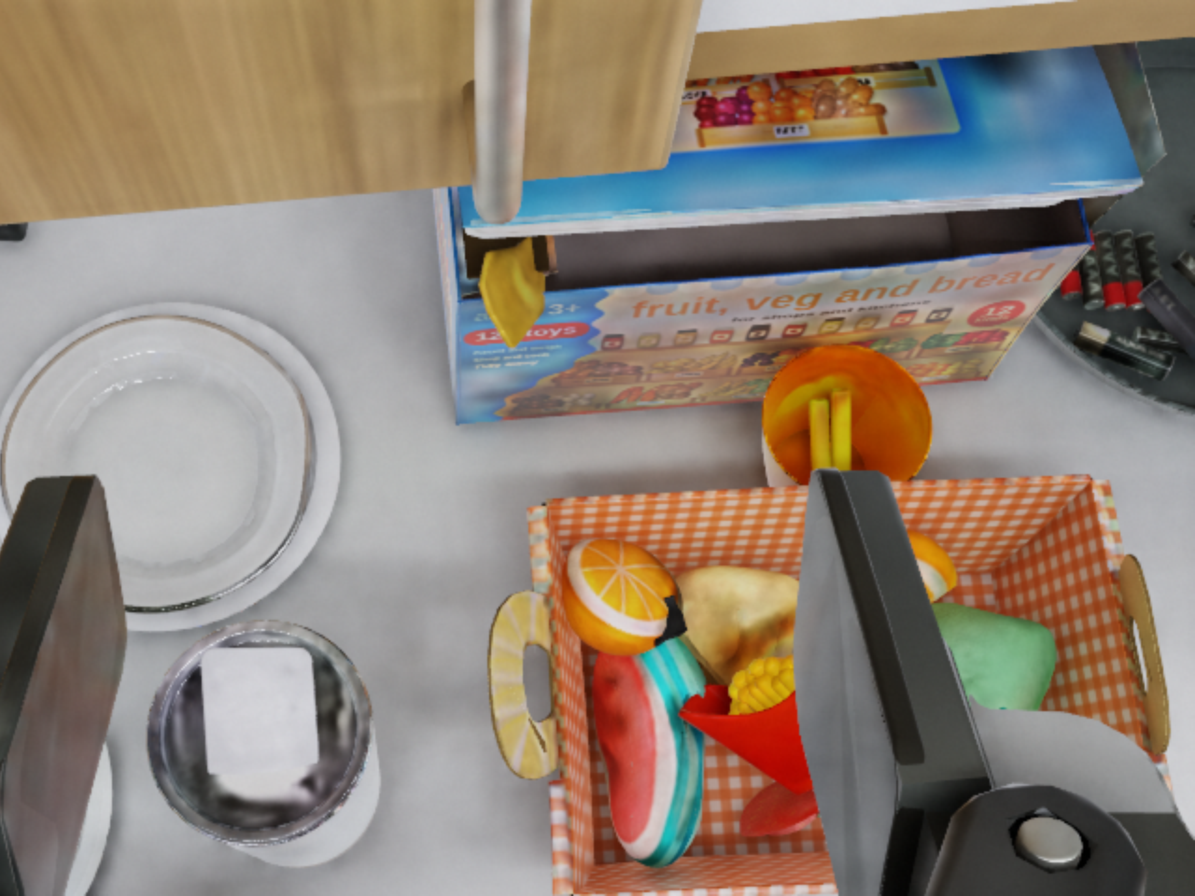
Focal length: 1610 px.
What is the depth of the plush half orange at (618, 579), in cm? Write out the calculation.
Actual span ≈ 5.6 cm
Endpoints: (613, 539), (630, 654)
Span in the image = √((630 − 613)² + (654 − 539)²) = 116 px
Distance = focal length × actual span ÷ span in the image = 1610 × 5.6 ÷ 116 = 77.7 cm
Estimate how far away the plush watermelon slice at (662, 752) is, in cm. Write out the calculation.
Actual span ≈ 5.1 cm
Endpoints: (599, 752), (705, 752)
Span in the image = 705 − 599 = 106 px
Distance = focal length × actual span ÷ span in the image = 1610 × 5.1 ÷ 106 = 77.5 cm
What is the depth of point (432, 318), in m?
0.863
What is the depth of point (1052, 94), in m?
0.671
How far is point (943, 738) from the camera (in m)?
0.111
